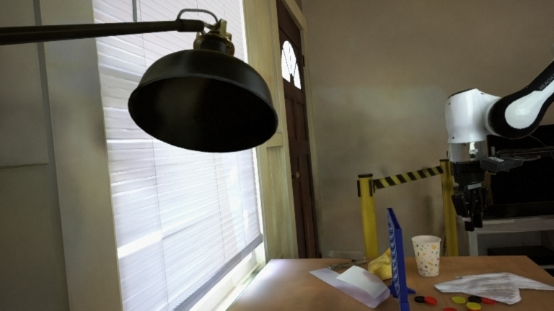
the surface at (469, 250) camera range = 2392 mm.
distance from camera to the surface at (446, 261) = 1293 mm.
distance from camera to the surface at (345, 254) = 1326 mm.
